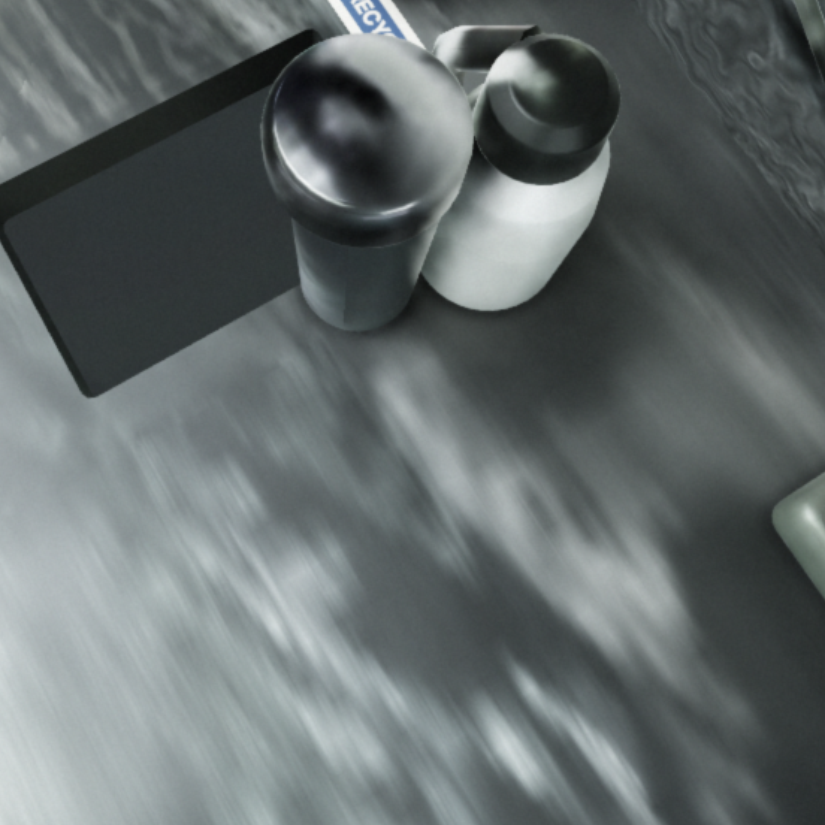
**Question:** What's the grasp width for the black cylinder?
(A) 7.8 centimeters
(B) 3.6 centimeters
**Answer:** A

